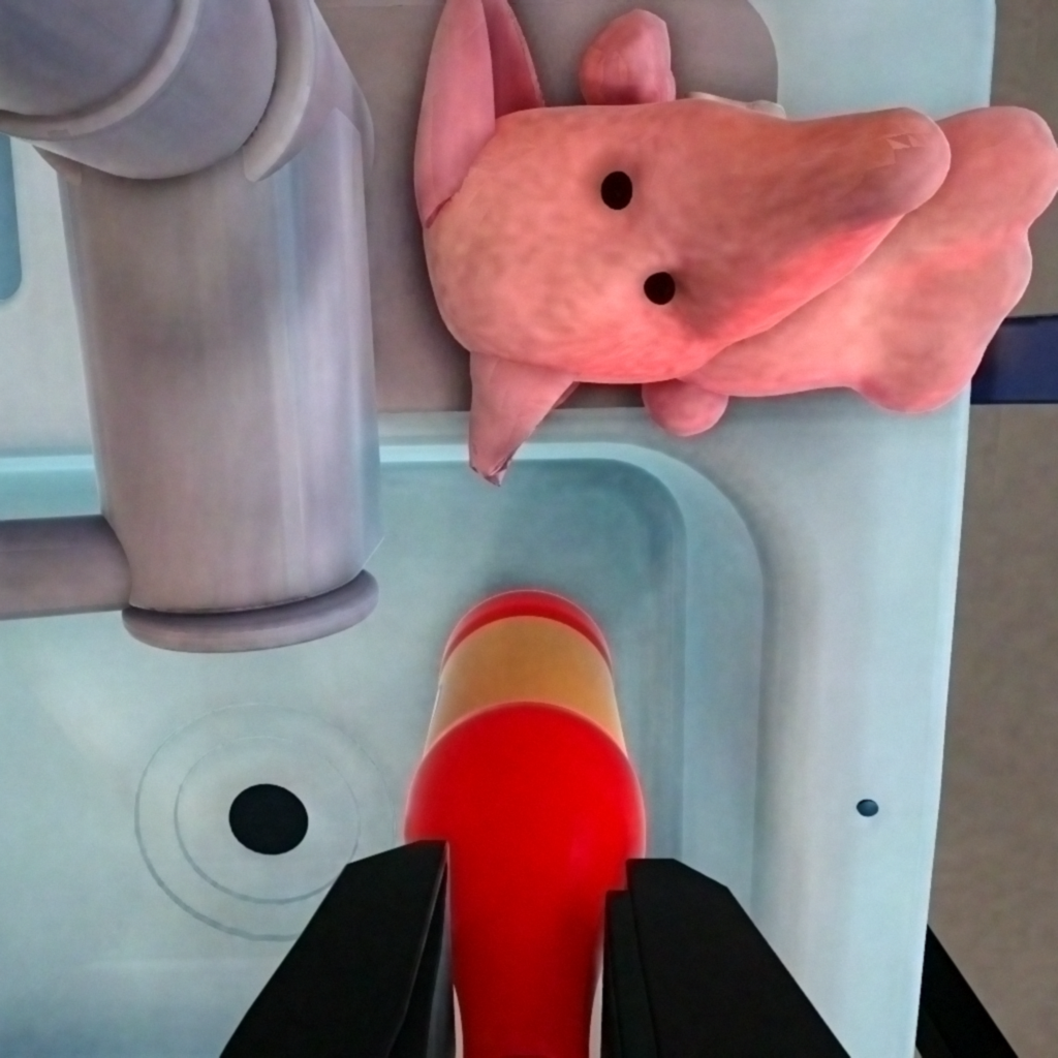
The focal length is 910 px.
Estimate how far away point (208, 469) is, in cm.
8.1
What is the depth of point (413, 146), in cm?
11.5
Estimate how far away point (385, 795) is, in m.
0.208
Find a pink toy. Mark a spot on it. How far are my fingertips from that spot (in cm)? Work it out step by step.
Where the fingertips would meet: at (527, 947), depth ≈ 10.3 cm
Pink toy: at (678, 274), depth ≈ 9.0 cm
Ahead = object depth − fingertip depth = 9.0 − 10.3 = -1.3 cm
Right of the fingertips ≈ 1.5 cm
Down from the fingertips ≈ -7.2 cm
Total distance = √(ahead² + right² + down²) = √((-1.3)² + 1.5² + (-7.2)²) = 7.5 cm
